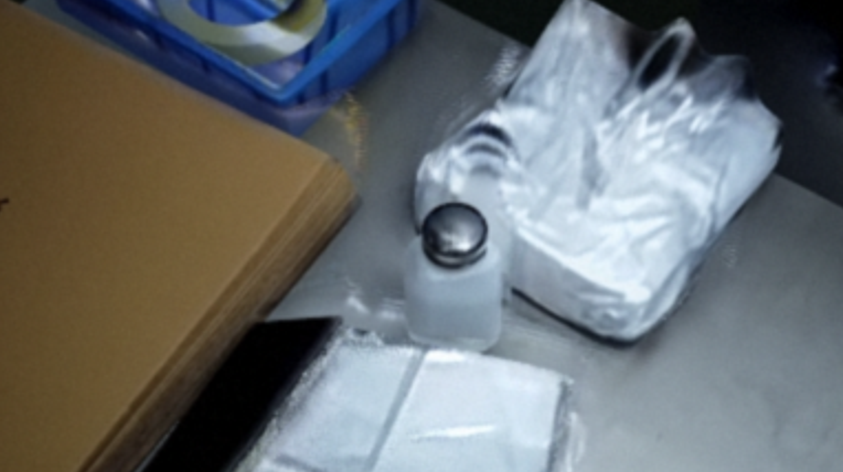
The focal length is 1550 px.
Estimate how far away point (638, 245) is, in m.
1.004
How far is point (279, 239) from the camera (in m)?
0.985
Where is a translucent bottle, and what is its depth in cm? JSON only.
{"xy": [464, 316], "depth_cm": 95.7}
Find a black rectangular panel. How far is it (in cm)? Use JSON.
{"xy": [246, 409], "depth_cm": 93.7}
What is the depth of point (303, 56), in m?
1.137
